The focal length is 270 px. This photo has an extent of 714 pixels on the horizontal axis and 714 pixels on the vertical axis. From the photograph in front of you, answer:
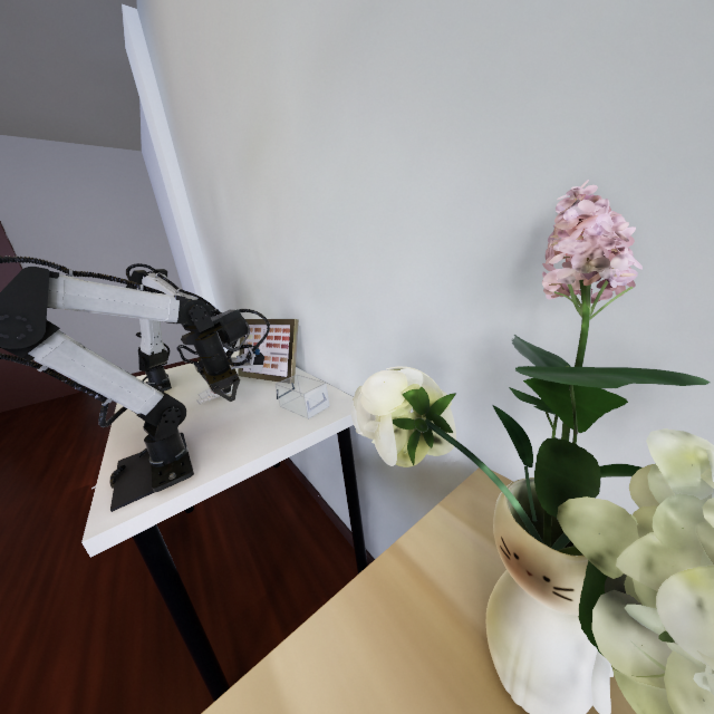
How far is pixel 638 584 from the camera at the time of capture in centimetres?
9.7

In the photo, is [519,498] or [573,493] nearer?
[573,493]

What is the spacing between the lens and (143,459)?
623 mm

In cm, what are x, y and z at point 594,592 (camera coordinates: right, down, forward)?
(12.5, 12.4, 14.3)

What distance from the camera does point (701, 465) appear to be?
9.4 centimetres

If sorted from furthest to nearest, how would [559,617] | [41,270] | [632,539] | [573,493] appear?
[41,270]
[559,617]
[573,493]
[632,539]

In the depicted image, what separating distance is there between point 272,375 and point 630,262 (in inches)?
37.52

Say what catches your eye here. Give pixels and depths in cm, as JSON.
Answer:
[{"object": "white rose", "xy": [386, 426], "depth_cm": 21.7}, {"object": "clear plastic box", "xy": [308, 394], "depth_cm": 71.3}, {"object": "pink flower stem", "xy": [597, 241], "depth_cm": 21.5}]

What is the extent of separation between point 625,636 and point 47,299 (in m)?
0.67

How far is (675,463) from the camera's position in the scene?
0.10 m

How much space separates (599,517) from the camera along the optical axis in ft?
0.36

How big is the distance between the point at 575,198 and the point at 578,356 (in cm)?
15.0

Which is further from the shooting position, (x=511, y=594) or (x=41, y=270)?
(x=41, y=270)

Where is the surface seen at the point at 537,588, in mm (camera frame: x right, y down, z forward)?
(119, 153, 180)

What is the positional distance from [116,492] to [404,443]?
611 mm

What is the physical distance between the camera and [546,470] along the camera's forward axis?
0.628 feet

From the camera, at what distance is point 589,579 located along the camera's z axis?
0.15 meters

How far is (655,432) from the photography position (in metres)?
0.10
